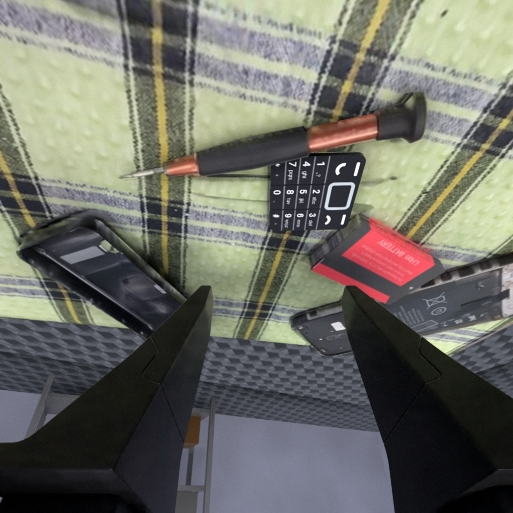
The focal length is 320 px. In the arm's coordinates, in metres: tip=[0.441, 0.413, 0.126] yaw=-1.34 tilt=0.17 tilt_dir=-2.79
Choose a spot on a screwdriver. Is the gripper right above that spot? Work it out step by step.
Screwdriver: at (238, 153)
Going straight down, the gripper lands at: (271, 205)
Gap right in the image ≈ -0.015 m
Gap up in the image ≈ 0.033 m
Image right, in the arm's axes = (cos(yaw), sin(yaw)) = (cos(-1.34), sin(-1.34)) = (0.229, -0.973)
Image up, in the arm's axes = (-sin(yaw), cos(yaw)) = (0.973, 0.229)
Move = gap right × image right + gap up × image up = -0.015 × (0.229, -0.973) + 0.033 × (0.973, 0.229) = (0.029, 0.022) m
Target = tip + move = (0.441, 0.413) + (0.029, 0.022) = (0.470, 0.435) m
Distance to move = √(0.029² + 0.022²) = 0.036 m
Lined up (within 0.02 m)? 0.036 ≥ 0.02, so no
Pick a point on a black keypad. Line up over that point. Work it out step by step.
Black keypad: at (333, 184)
Going straight down, the gripper lands at: (271, 205)
Gap right in the image ≈ 0.029 m
Gap up in the image ≈ 0.013 m
Image right, in the arm's axes = (cos(yaw), sin(yaw)) = (cos(-1.34), sin(-1.34)) = (0.229, -0.973)
Image up, in the arm's axes = (-sin(yaw), cos(yaw)) = (0.973, 0.229)
Move = gap right × image right + gap up × image up = 0.029 × (0.229, -0.973) + 0.013 × (0.973, 0.229) = (0.019, -0.025) m
Target = tip + move = (0.441, 0.413) + (0.019, -0.025) = (0.460, 0.388) m
Distance to move = √(0.019² + (-0.025)²) = 0.031 m
Already lined up (within 0.02 m)? 0.031 ≥ 0.02, so no
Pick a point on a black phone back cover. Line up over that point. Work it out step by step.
Black phone back cover: at (90, 260)
Going straight down, the gripper lands at: (271, 205)
Gap right in the image ≈ -0.107 m
Gap up in the image ≈ -0.043 m
Image right, in the arm's axes = (cos(yaw), sin(yaw)) = (cos(-1.34), sin(-1.34)) = (0.229, -0.973)
Image up, in the arm's axes = (-sin(yaw), cos(yaw)) = (0.973, 0.229)
Move = gap right × image right + gap up × image up = -0.107 × (0.229, -0.973) + (-0.043) × (0.973, 0.229) = (-0.066, 0.094) m
Target = tip + move = (0.441, 0.413) + (-0.066, 0.094) = (0.375, 0.507) m
Distance to move = √((-0.066)² + 0.094²) = 0.115 m
Already lined up (within 0.02 m)? 0.115 ≥ 0.02, so no
